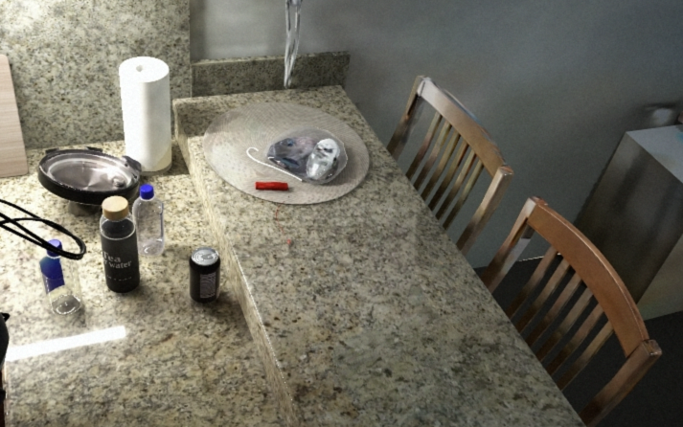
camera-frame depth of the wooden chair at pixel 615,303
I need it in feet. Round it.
5 ft.

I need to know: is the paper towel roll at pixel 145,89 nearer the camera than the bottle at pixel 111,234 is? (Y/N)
N.

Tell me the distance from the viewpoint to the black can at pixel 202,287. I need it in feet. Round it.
5 ft.

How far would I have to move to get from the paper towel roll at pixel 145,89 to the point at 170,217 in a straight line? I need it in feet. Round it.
1 ft.

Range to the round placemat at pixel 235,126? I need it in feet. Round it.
6 ft.

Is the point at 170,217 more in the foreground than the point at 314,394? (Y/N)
N.

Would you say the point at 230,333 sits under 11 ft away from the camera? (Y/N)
Y.

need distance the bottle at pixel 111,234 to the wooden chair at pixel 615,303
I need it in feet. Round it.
3 ft.

